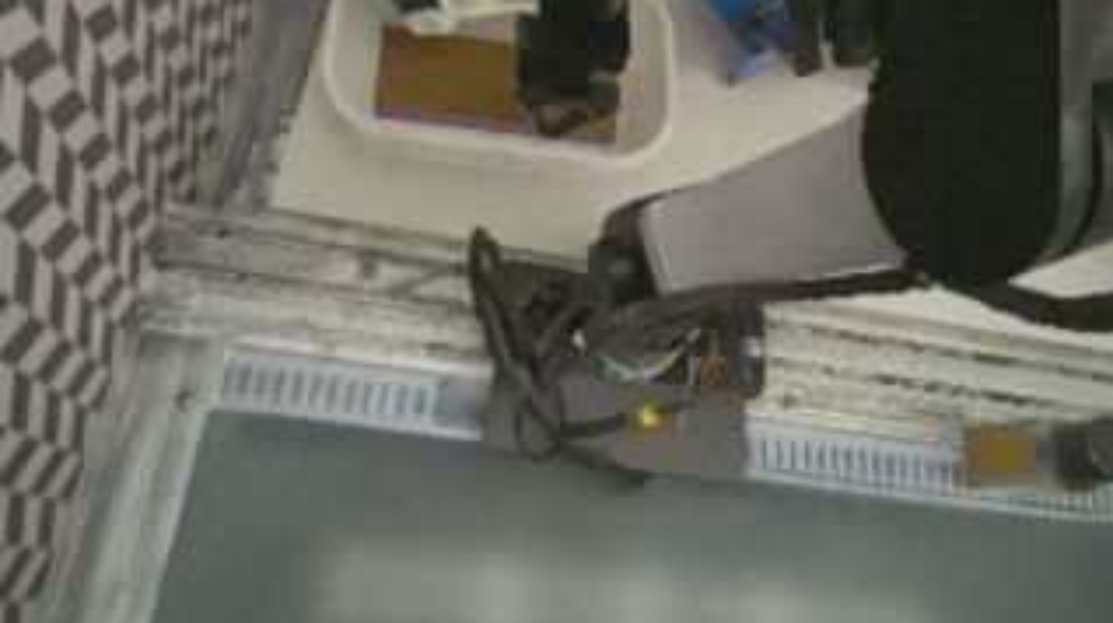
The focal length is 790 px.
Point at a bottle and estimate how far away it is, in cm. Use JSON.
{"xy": [1009, 456], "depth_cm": 55.0}
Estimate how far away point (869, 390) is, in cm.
59.9
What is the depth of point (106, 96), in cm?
40.9
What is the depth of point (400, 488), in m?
0.505
